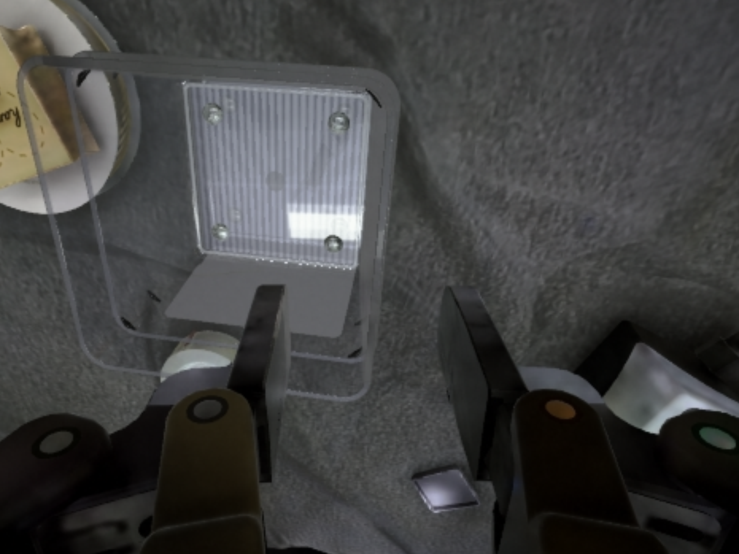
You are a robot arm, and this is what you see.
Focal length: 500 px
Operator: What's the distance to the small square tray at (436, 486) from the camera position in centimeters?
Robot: Around 31.4 centimetres
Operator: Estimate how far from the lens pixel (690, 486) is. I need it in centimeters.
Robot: Around 6.5 centimetres
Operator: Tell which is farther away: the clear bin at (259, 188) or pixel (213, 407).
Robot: The clear bin at (259, 188)
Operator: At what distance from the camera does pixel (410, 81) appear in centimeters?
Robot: Around 20.8 centimetres
